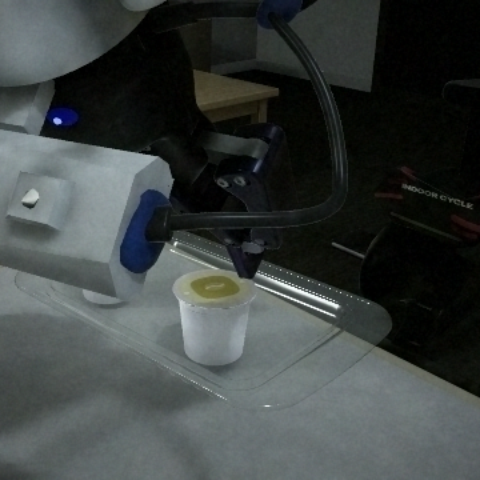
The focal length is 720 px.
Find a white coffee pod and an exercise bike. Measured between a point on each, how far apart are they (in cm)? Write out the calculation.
White coffee pod: pixel (211, 311), depth ~ 41.2 cm
Exercise bike: pixel (406, 282), depth ~ 173.9 cm
Gap across the image ~ 51.8 cm
Depth gap = 173.9 - 41.2 = 132.7 cm
Total distance = sqrt(gap across the image**2 + depth gap**2) = sqrt(51.8**2 + 132.7**2) = 142.5 cm
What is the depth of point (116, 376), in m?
0.430
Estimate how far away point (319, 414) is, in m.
0.398
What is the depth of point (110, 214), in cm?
19.8
